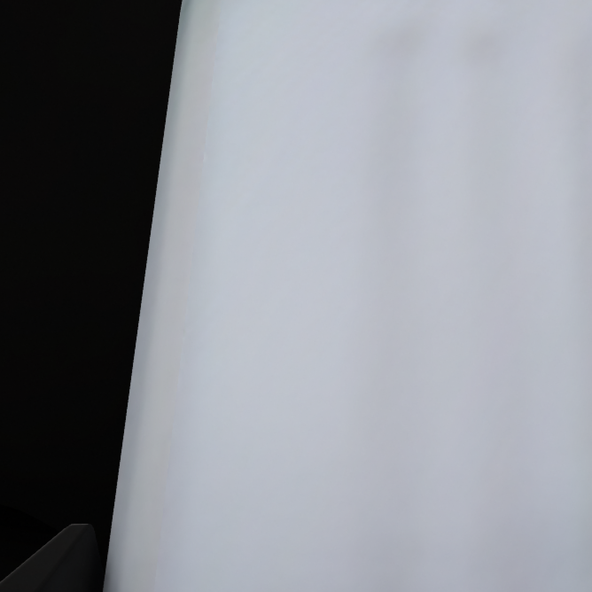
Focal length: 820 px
Seen from the camera, the surface at <58, 463> lies at a depth of nineteen centimetres.
Measured from the camera, the farther of the surface at <247, 568> and the surface at <44, 266> is the surface at <44, 266>.
From the lens, the surface at <263, 551> is about ten centimetres away.
The actual distance between the surface at <91, 504> and the white power bank at <380, 286> is close to eleven centimetres.
Of the surface at <91, 504> and the surface at <353, 572>, the lower depth value goes to the surface at <353, 572>.
The surface at <373, 48> sits twelve centimetres from the camera.
By my estimate, the white power bank at <380, 286> is eleven centimetres from the camera.
Between the surface at <58, 463> and the surface at <263, 551>, the distance is ten centimetres.
